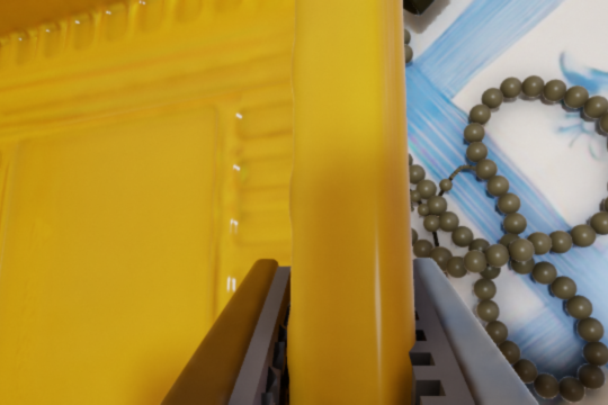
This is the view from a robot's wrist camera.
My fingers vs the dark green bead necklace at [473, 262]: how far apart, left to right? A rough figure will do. Around 2 inches right.
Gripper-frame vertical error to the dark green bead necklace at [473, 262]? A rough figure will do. Go 1 inch down.
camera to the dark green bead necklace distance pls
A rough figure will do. Approximately 6 inches.
